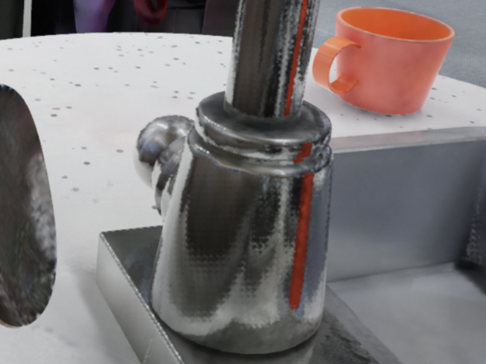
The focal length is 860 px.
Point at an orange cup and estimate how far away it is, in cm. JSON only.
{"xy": [385, 63], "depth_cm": 41.2}
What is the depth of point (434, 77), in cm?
42.5
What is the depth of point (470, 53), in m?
0.843
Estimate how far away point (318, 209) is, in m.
0.210
